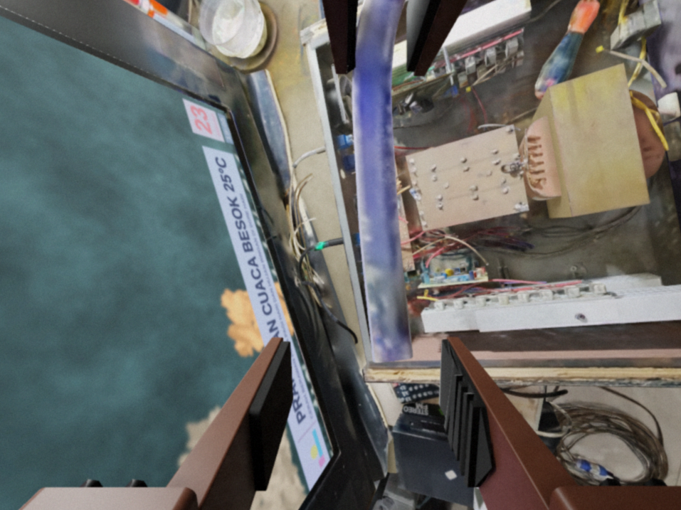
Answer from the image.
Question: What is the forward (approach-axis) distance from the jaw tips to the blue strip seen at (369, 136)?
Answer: About 0.013 metres.

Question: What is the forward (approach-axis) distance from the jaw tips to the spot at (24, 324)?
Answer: About 0.082 metres.

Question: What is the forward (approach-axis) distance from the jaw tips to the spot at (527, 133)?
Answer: About 0.241 metres.

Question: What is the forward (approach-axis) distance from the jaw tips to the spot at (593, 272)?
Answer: About 0.263 metres.

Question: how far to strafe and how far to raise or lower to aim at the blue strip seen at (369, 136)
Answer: Approximately 0.002 metres to the right and 0.086 metres up.

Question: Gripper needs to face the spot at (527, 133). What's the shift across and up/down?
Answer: 0.182 metres to the right and 0.122 metres up, then it's aligned.

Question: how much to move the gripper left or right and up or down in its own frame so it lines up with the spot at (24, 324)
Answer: Aligning the claw with the spot at (24, 324) in the tool frame takes 0.224 metres to the left and 0.023 metres down.

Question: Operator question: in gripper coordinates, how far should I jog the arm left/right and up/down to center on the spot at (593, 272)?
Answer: To line the gripper up with the spot at (593, 272) in its own frame, it should move 0.298 metres to the right and 0.042 metres down.

